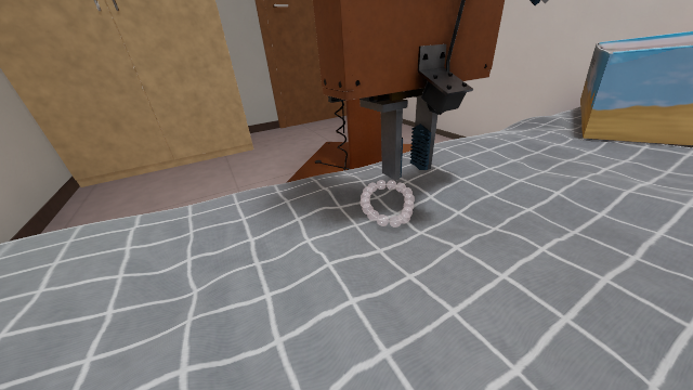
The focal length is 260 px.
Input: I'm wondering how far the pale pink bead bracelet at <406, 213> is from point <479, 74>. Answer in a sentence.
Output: A straight line from point <479, 74> to the pale pink bead bracelet at <406, 213> would be 14.6 centimeters long.
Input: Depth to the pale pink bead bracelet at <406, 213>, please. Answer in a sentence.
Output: From the viewpoint of this photo, the pale pink bead bracelet at <406, 213> is 24.2 centimeters away.
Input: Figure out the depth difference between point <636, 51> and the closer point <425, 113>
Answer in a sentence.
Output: From the viewpoint, point <636, 51> is farther than point <425, 113> by approximately 7.9 centimeters.
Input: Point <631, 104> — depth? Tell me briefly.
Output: The distance from the camera to point <631, 104> is 35.4 centimeters.
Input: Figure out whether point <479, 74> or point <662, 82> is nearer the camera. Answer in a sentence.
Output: Out of point <662, 82> and point <479, 74>, closest to the camera is point <479, 74>.
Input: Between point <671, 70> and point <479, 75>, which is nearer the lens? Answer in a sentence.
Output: Out of point <479, 75> and point <671, 70>, closest to the camera is point <479, 75>.
